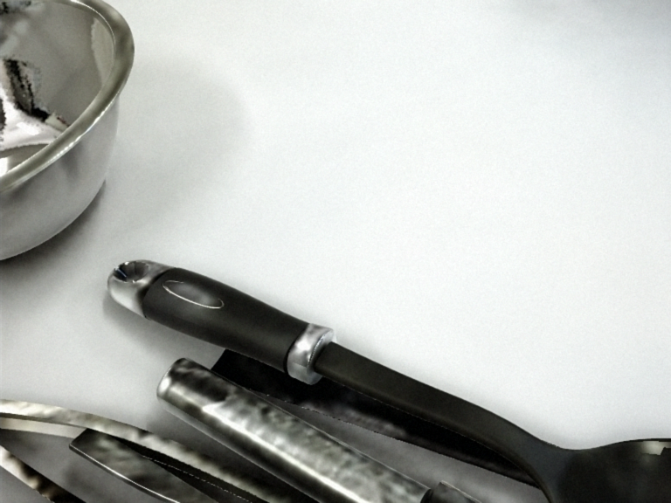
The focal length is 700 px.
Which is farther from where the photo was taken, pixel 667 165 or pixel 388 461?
pixel 667 165

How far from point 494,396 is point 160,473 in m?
0.138

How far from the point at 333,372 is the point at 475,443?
0.062 m

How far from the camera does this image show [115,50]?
0.358m

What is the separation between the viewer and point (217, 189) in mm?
396

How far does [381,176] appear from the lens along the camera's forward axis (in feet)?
1.264

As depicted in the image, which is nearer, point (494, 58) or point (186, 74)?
point (494, 58)

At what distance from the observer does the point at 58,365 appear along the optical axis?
33.2 cm

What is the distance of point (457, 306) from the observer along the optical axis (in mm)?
323

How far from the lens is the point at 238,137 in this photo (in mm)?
424

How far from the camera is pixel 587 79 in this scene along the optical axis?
1.363 feet

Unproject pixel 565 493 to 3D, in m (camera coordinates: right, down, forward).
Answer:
(0.079, 0.083, 0.239)

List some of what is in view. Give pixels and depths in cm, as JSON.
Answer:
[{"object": "metal utensil", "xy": [102, 458], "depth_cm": 27.6}]

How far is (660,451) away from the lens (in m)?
0.248

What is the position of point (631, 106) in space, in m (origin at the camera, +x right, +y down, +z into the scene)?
(0.167, -0.082, 0.395)

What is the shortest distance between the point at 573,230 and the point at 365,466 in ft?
0.536

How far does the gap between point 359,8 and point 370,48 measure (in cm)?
5.2

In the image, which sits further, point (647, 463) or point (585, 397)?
point (585, 397)
